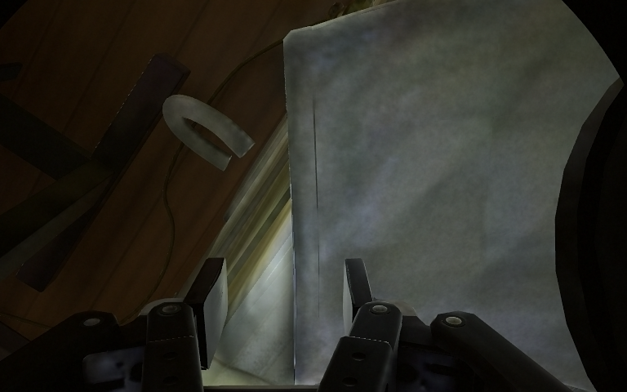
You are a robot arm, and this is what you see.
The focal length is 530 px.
Camera frame vertical offset sign from the gripper's centerline for the surface at column 541, row 345: down
fingertip distance (the surface at column 329, row 252): 1.4 inches
Wrist-cam up/down from the gripper's centerline toward the surface at column 476, row 121: up
the surface at column 541, row 345 left/right of gripper: right
the surface at column 476, row 121 L-R distance from jaws: right: 2.9 inches
